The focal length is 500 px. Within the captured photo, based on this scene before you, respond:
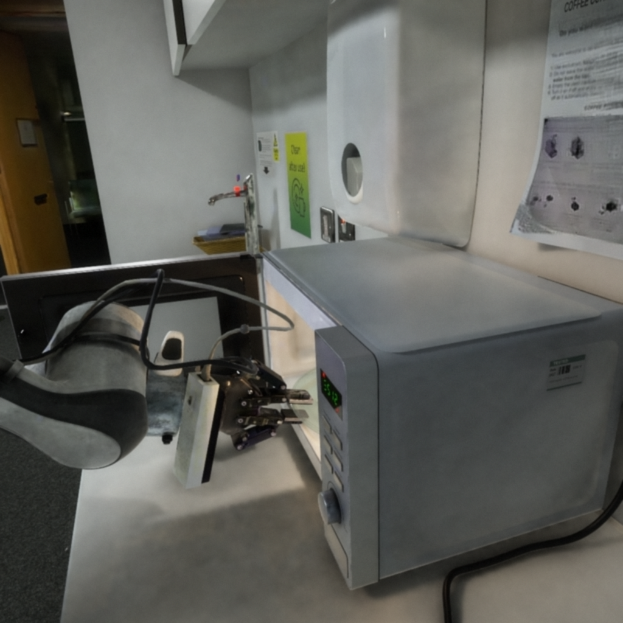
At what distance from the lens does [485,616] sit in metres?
0.459

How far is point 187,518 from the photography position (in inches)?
23.45

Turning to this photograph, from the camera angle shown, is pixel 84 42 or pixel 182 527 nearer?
pixel 182 527

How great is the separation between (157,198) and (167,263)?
1.200 m

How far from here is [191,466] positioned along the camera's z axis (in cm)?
56.2

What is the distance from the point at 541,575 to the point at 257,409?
0.371 metres

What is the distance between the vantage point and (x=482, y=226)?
0.696m

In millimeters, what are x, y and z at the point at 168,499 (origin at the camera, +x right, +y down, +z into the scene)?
(-180, 237, 629)

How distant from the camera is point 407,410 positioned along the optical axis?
420 millimetres

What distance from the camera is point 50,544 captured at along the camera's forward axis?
1767mm

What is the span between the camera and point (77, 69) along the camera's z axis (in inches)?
64.39

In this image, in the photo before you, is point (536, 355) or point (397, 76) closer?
point (536, 355)

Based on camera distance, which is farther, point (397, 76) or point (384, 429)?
point (397, 76)

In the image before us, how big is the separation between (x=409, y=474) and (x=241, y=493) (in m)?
0.273

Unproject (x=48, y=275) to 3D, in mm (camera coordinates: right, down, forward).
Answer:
(-370, -50, 704)

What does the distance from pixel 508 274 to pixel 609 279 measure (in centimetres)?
11.2

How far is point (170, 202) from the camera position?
1.855 meters
